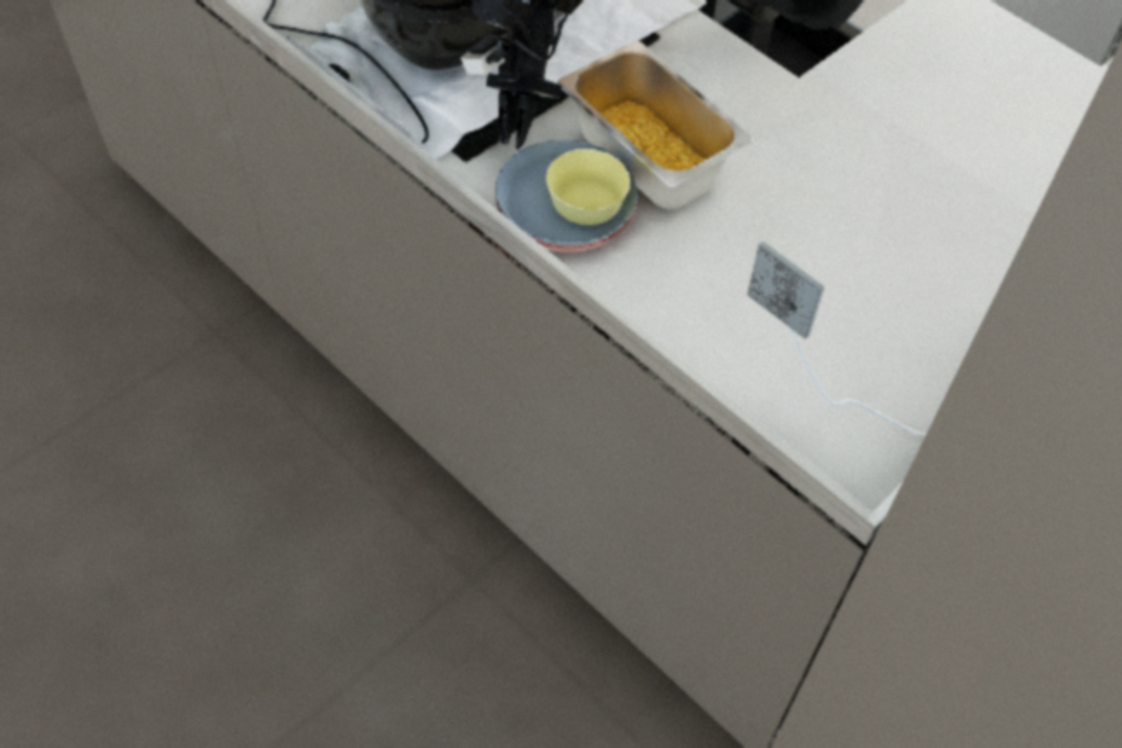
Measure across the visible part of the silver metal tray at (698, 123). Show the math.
True size ≈ 26.0 cm
Edge pixels: (583, 65), (716, 181)
Size in pixels = √((716 − 583)² + (181 − 65)²) = 176 px
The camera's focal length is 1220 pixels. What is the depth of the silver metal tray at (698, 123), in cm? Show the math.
Distance from the camera = focal length × true size ÷ size in pixels = 1220 × 26.0 ÷ 176 = 180.2 cm
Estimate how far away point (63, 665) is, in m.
2.15
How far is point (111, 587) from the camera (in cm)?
223.7
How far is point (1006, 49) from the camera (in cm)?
206.0
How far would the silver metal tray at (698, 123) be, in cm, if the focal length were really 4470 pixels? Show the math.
Distance from the camera = focal length × true size ÷ size in pixels = 4470 × 26.0 ÷ 176 = 660.3 cm
